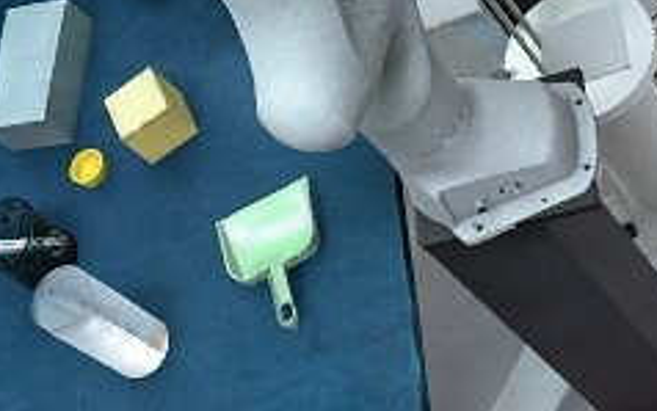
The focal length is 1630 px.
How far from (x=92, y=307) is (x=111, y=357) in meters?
0.091

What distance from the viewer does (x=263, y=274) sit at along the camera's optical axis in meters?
1.855

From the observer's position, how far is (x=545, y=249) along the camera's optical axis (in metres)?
1.838

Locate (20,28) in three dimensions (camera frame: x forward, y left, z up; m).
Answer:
(2.139, 0.401, 0.231)

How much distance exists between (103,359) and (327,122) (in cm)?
52.0

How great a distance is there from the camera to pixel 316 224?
1.853 metres

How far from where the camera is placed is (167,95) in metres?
1.984

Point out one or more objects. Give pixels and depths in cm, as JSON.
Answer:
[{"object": "tall cylinder", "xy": [62, 296], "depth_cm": 184.2}, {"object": "grey box", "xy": [23, 73], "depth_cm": 210.2}, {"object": "yellow cube", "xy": [161, 114], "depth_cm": 196.2}, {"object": "light green dustpan", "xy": [277, 224], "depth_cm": 190.0}]

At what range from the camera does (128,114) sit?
198.1 centimetres

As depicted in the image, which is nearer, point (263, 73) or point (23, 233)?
point (263, 73)

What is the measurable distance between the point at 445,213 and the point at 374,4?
320 millimetres

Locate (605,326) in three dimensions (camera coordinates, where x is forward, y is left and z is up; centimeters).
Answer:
(204.2, -34.8, -15.2)

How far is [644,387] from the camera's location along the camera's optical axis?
7.338ft

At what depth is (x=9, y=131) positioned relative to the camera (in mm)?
2091

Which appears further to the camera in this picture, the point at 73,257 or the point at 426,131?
the point at 73,257

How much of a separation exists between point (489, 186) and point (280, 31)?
37.6 centimetres

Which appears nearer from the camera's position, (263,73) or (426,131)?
(263,73)

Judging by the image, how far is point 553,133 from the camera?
1.702 metres
